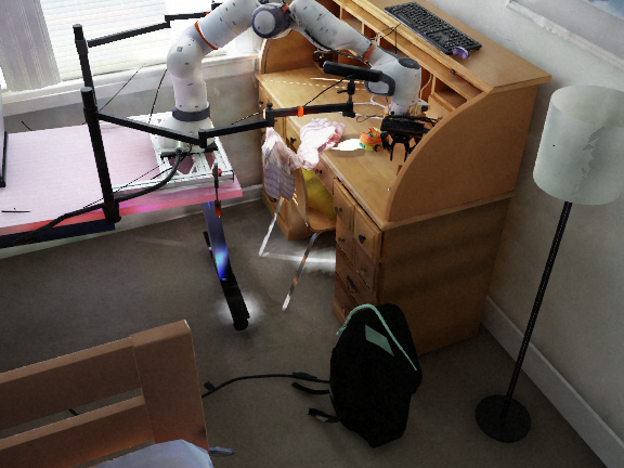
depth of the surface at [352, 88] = 1.84 metres
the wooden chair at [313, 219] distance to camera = 2.65 metres
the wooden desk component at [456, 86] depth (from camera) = 2.05 metres
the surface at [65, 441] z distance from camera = 1.49 metres
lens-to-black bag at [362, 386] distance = 2.21 metres
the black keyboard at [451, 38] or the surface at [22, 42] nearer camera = the black keyboard at [451, 38]
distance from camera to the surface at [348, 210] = 2.29 metres
